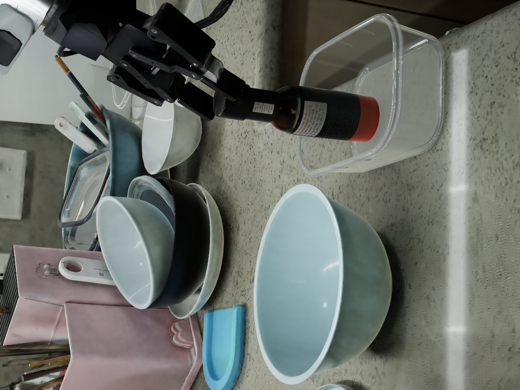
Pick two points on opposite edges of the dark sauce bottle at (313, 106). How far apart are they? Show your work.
True size ≈ 4.7 cm
Opposite edges: (309, 136), (316, 87)
Size in the image = √((316 − 309)² + (136 − 87)²) = 49 px
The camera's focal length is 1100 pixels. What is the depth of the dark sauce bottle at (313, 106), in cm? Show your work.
Depth = focal length × true size / size in the image = 1100 × 4.7 / 49 = 105.5 cm
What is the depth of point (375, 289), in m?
0.967
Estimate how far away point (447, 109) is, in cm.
96.2
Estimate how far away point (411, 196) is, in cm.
100.2
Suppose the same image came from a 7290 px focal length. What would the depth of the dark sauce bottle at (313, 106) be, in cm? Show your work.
Depth = focal length × true size / size in the image = 7290 × 4.7 / 49 = 699.2 cm
